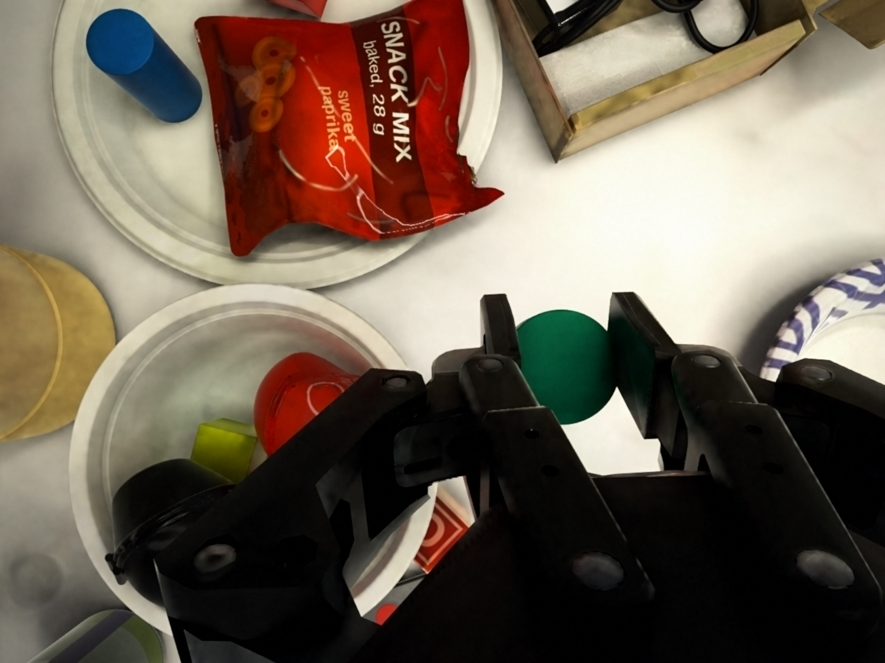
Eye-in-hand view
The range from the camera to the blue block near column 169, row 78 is 295mm.
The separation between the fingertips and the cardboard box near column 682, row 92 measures 190mm.
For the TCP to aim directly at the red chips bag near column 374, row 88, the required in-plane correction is 62mm to the left and 47mm up.
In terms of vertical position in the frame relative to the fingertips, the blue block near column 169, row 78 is further up.
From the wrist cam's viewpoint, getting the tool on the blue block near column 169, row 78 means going up.
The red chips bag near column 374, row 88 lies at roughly 290mm from the camera.
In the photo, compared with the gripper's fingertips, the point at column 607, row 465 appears lower.
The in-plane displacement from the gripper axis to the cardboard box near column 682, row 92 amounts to 82mm to the right and 45mm up.
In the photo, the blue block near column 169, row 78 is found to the left of the gripper.
